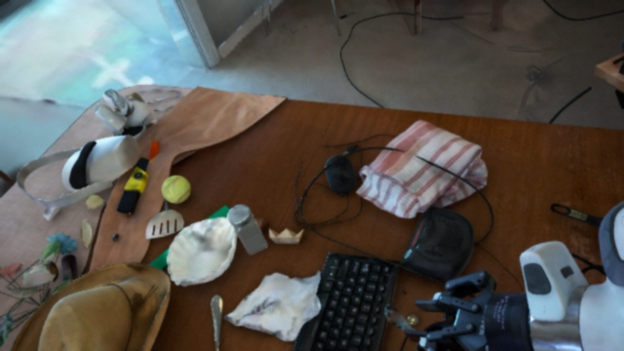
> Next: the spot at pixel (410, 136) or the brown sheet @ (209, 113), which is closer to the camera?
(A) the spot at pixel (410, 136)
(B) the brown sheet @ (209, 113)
(A) the spot at pixel (410, 136)
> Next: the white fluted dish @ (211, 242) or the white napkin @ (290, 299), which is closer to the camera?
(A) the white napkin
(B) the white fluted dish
(A) the white napkin
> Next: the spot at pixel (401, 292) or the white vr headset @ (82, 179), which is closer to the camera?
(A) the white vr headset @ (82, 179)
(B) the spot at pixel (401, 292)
(B) the spot at pixel (401, 292)
